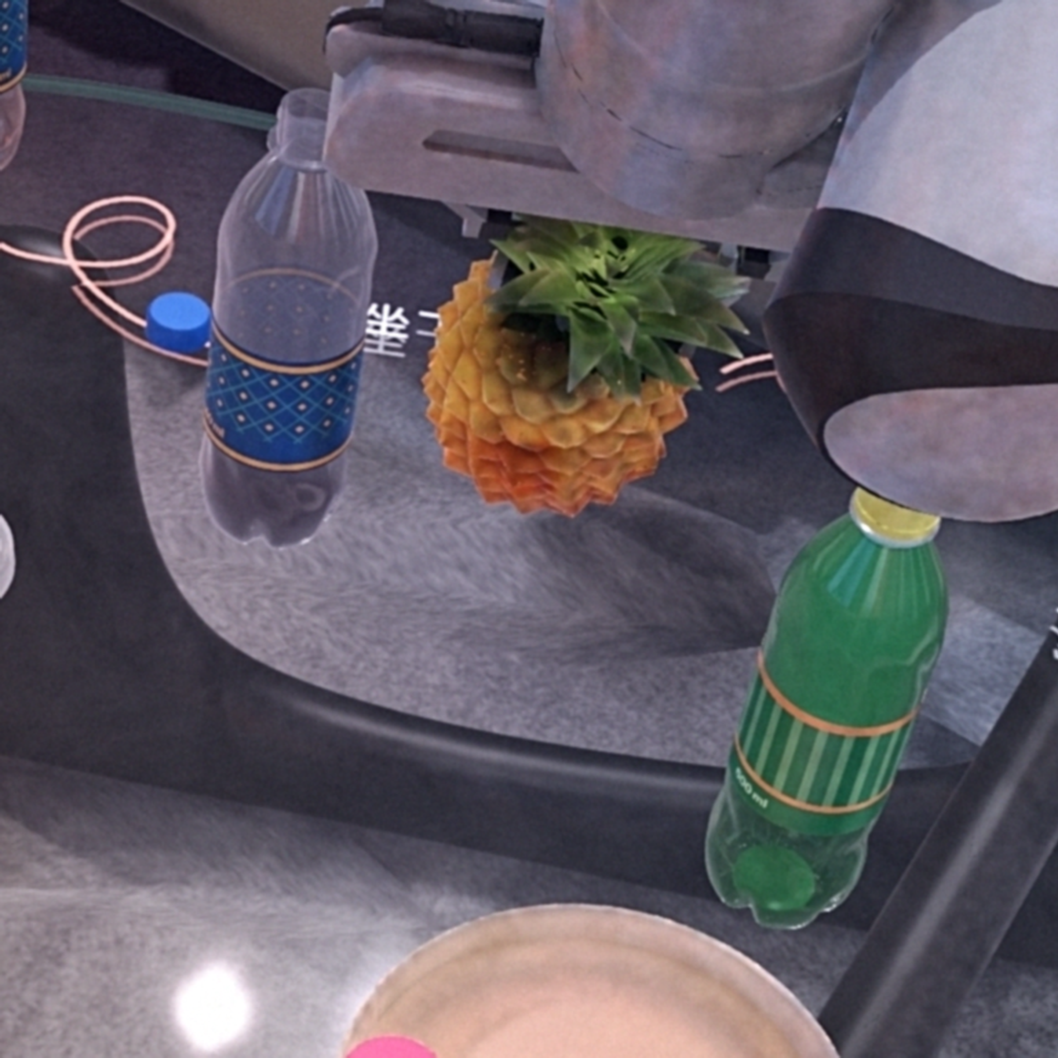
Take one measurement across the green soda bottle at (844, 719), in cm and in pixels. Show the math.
Actual size ≈ 6.3 cm
Endpoints: (748, 690), (908, 739)
Size in pixels = √((908 - 748)² + (739 - 690)²) = 167 px
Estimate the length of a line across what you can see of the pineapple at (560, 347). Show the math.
Actual size ≈ 9.3 cm
Endpoints: (468, 277), (669, 430)
Size in pixels = √((669 - 468)² + (430 - 277)²) = 253 px
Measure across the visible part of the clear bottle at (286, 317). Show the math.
Actual size ≈ 6.3 cm
Endpoints: (212, 308), (366, 328)
Size in pixels = √((366 - 212)² + (328 - 308)²) = 155 px
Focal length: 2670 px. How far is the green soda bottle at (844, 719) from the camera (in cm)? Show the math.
Depth = focal length × actual size / size in pixels = 2670 × 6.3 / 167 = 100.7 cm
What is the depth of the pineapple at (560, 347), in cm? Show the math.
Depth = focal length × actual size / size in pixels = 2670 × 9.3 / 253 = 98.1 cm
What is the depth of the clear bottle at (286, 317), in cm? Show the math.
Depth = focal length × actual size / size in pixels = 2670 × 6.3 / 155 = 108.5 cm
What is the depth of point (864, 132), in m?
0.648
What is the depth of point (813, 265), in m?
0.633
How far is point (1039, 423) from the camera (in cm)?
61.4
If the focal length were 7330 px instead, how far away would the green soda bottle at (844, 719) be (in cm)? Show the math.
Depth = focal length × actual size / size in pixels = 7330 × 6.3 / 167 = 276.5 cm
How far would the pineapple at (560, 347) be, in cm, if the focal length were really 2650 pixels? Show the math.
Depth = focal length × actual size / size in pixels = 2650 × 9.3 / 253 = 97.4 cm
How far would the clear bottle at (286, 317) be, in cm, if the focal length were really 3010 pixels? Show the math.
Depth = focal length × actual size / size in pixels = 3010 × 6.3 / 155 = 122.3 cm
